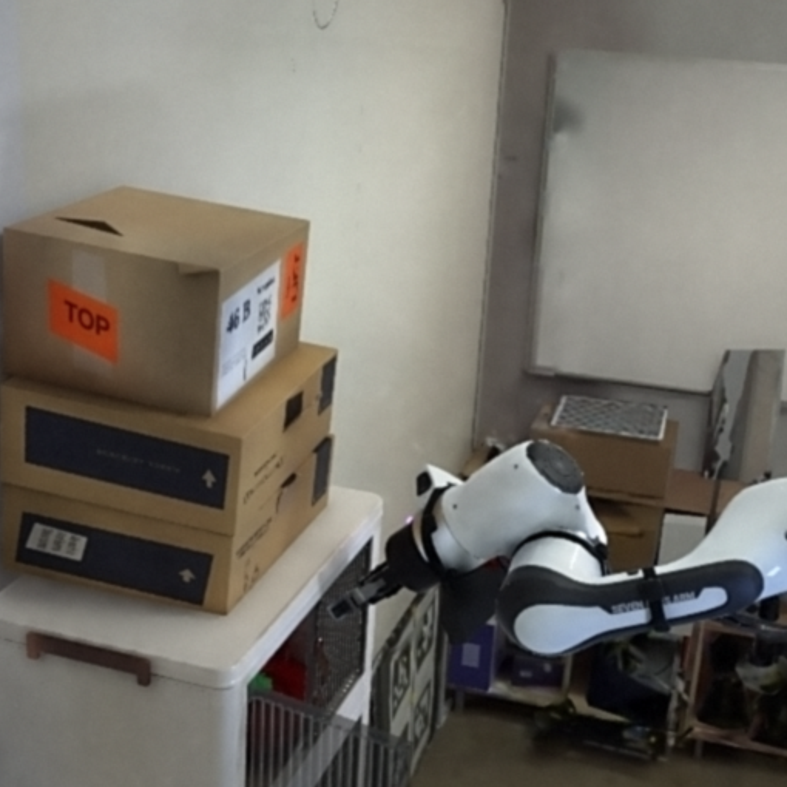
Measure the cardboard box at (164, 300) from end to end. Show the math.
True span ≈ 34.3 cm
Opposite edges: (3, 271), (300, 326)
Apparent span = √((300 - 3)² + (326 - 271)²) = 302 px
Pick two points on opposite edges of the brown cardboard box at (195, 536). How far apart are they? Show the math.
True span ≈ 36.0 cm
Opposite edges: (3, 565), (314, 519)
Apparent span = √((314 - 3)² + (565 - 519)²) = 314 px
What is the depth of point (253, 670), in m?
1.319
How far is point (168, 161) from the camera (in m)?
1.686
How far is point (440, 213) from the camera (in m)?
3.111
